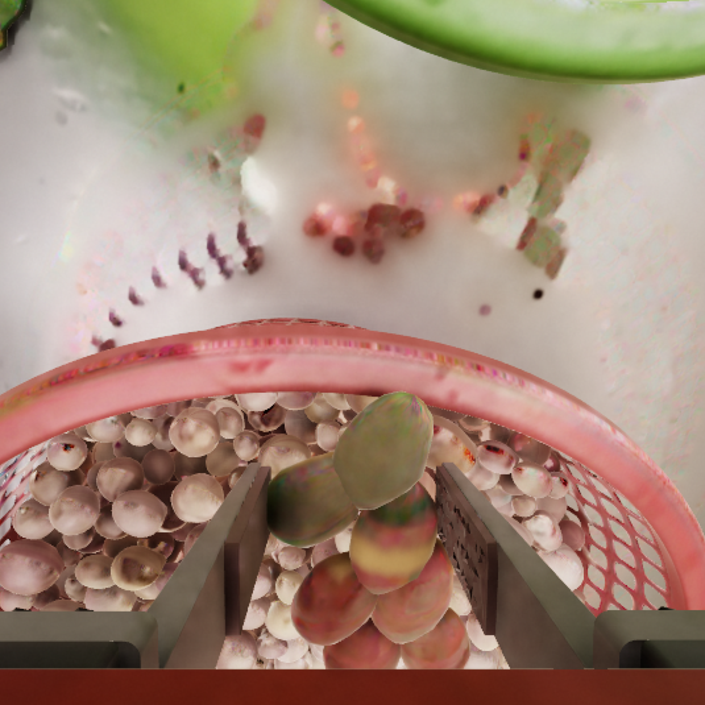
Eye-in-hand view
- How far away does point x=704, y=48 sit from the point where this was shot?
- 6.3 inches
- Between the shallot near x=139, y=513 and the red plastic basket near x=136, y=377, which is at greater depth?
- the shallot
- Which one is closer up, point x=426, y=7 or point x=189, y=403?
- point x=426, y=7
